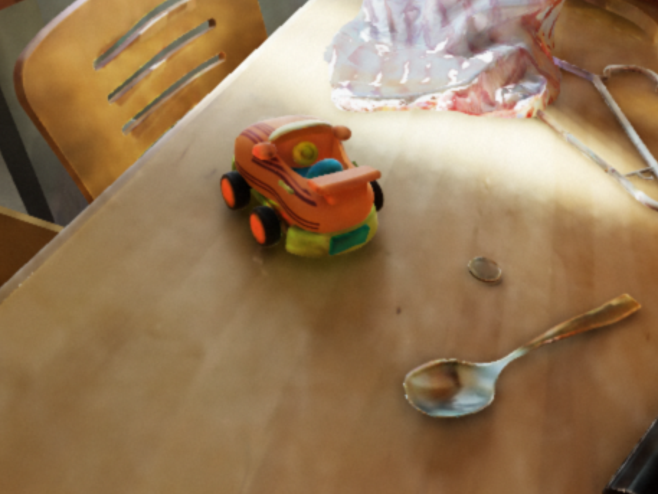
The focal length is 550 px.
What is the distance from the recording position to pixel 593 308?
1.227ft

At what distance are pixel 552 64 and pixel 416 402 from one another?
18.94 inches

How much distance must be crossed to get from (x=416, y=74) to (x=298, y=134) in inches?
9.40

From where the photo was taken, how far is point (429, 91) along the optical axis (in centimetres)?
53.7

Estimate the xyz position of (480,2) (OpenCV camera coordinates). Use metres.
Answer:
(0.162, -0.260, 0.597)

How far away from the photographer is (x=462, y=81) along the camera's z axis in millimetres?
541

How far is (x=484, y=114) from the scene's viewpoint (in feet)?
1.819

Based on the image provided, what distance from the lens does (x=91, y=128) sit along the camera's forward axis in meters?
0.553

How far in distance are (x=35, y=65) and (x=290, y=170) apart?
0.269 metres

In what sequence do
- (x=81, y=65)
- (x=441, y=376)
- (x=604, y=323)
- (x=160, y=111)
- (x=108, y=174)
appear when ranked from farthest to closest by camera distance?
(x=160, y=111) → (x=108, y=174) → (x=81, y=65) → (x=604, y=323) → (x=441, y=376)

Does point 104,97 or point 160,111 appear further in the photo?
point 160,111

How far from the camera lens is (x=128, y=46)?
60.0cm

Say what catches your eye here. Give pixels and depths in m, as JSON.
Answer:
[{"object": "metal spoon", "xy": [471, 388], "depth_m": 0.315}, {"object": "wooden chair", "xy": [78, 94], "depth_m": 0.537}, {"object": "small coin", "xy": [487, 270], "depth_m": 0.392}, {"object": "metal clothes hanger", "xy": [609, 69], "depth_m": 0.676}, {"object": "orange toy car", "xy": [311, 150], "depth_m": 0.388}]

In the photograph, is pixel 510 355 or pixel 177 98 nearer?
pixel 510 355

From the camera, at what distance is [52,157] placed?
92.6 centimetres

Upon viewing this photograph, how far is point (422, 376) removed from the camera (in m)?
0.307

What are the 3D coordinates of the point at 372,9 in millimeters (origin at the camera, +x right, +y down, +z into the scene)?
(51, -274, 656)

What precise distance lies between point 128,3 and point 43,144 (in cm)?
40.0
